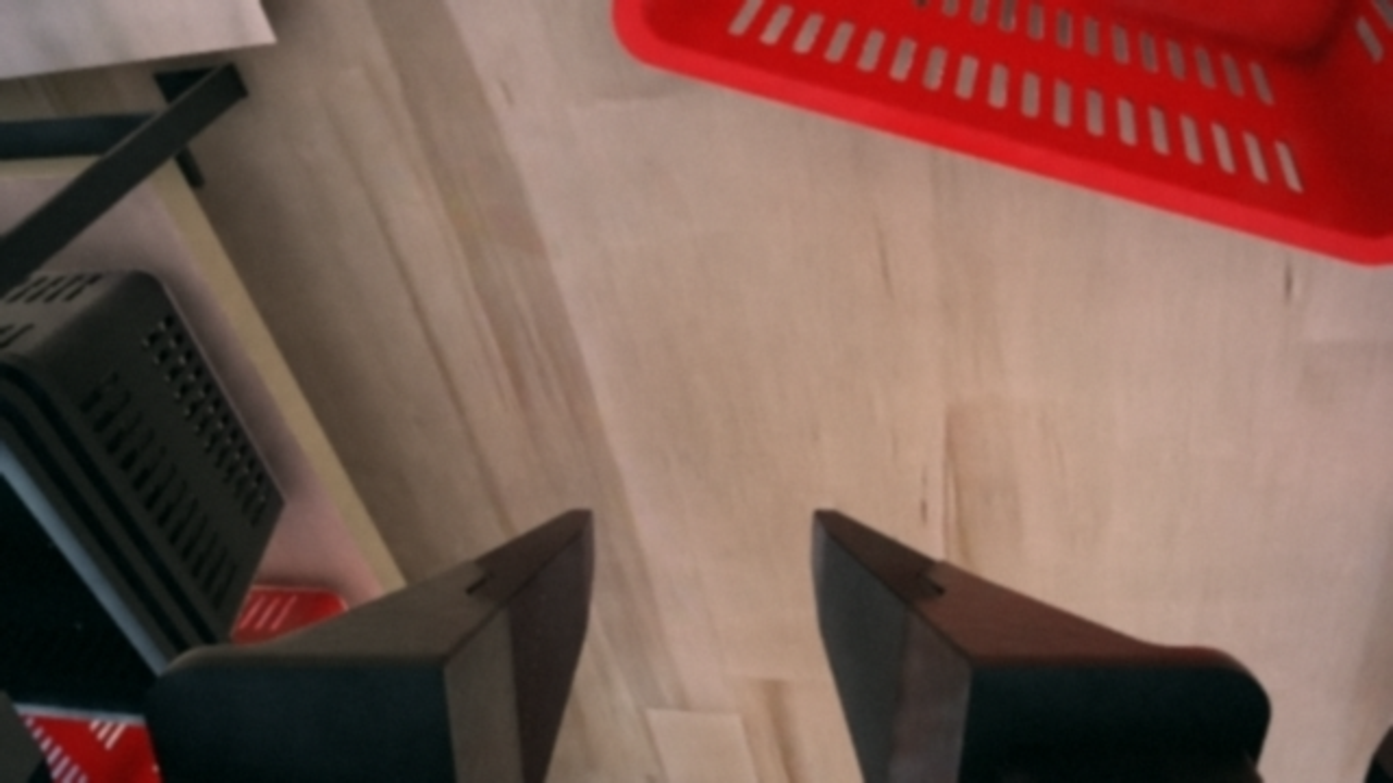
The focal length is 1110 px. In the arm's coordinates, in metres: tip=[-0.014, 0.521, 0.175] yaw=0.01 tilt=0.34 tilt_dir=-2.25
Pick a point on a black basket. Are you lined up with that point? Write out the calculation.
Black basket: at (20, 470)
Where the gripper would land: (821, 124)
Gap right in the picture ≈ -0.156 m
Gap up in the picture ≈ -0.040 m
Picture right, in the arm's axes = (cos(yaw), sin(yaw)) = (cos(0.01), sin(0.01)) = (1.000, 0.010)
Picture up, in the arm's axes = (-sin(yaw), cos(yaw)) = (-0.010, 1.000)
Move = gap right × picture right + gap up × picture up = -0.156 × (1.000, 0.010) + (-0.040) × (-0.010, 1.000) = (-0.156, -0.042) m
New position = tip + move = (-0.014, 0.521) + (-0.156, -0.042) = (-0.170, 0.479) m
Length of the move = √((-0.156)² + (-0.042)²) = 0.162 m
Lined up (within 0.02 m)? 0.162 ≥ 0.02, so no
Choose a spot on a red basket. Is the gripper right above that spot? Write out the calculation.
Red basket: at (1289, 38)
Where the gripper would land: (821, 124)
Gap right in the picture ≈ 0.099 m
Gap up in the picture ≈ 0.033 m
Picture right, in the arm's axes = (cos(yaw), sin(yaw)) = (cos(0.01), sin(0.01)) = (1.000, 0.010)
Picture up, in the arm's axes = (-sin(yaw), cos(yaw)) = (-0.010, 1.000)
Move = gap right × picture right + gap up × picture up = 0.099 × (1.000, 0.010) + 0.033 × (-0.010, 1.000) = (0.099, 0.034) m
New position = tip + move = (-0.014, 0.521) + (0.099, 0.034) = (0.085, 0.555) m
Length of the move = √(0.099² + 0.034²) = 0.105 m
Lined up (within 0.02 m)? 0.105 ≥ 0.02, so no
